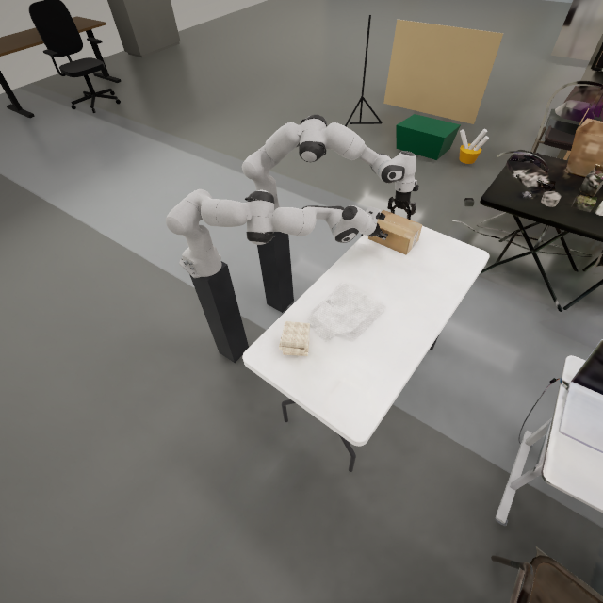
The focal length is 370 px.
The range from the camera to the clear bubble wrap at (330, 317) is 5.3 feet.
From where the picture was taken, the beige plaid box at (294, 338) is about 4.8 feet away.
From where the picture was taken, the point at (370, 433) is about 4.3 feet away.
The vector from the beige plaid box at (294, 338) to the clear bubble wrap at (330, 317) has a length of 0.8 feet.
